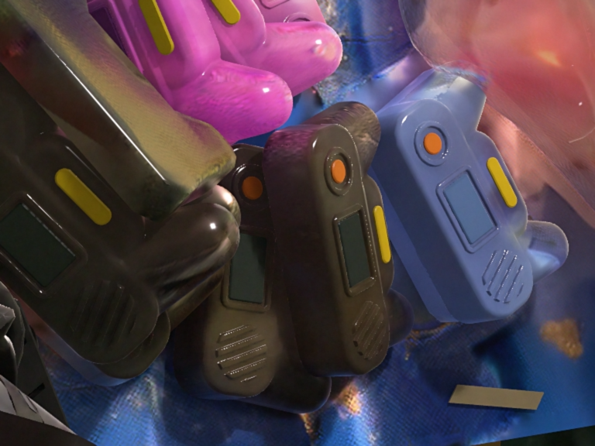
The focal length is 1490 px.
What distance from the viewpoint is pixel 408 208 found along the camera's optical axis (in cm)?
68.4

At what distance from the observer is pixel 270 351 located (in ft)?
2.093

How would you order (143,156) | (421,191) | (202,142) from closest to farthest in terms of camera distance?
(143,156)
(202,142)
(421,191)

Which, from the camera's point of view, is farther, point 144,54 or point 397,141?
point 397,141

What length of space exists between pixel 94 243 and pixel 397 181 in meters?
0.182

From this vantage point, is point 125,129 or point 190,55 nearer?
point 125,129

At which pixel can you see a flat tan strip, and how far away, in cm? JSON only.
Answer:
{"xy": [510, 396], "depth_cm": 73.9}

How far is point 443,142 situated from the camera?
68.0 centimetres

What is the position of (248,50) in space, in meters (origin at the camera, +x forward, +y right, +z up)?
(0.627, -0.021, 0.073)

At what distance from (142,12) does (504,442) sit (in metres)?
0.859

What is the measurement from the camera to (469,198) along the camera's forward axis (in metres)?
0.683

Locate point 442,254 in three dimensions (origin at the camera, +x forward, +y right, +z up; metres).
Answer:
(0.684, 0.067, -0.014)

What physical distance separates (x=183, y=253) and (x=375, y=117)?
15.1 cm

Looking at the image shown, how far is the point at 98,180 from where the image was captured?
544 millimetres

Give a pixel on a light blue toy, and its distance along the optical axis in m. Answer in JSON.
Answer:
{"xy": [436, 145], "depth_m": 0.676}

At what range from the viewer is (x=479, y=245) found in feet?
2.239

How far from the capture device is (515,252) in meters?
0.696

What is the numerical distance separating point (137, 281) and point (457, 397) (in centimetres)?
22.8

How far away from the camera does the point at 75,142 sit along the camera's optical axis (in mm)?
536
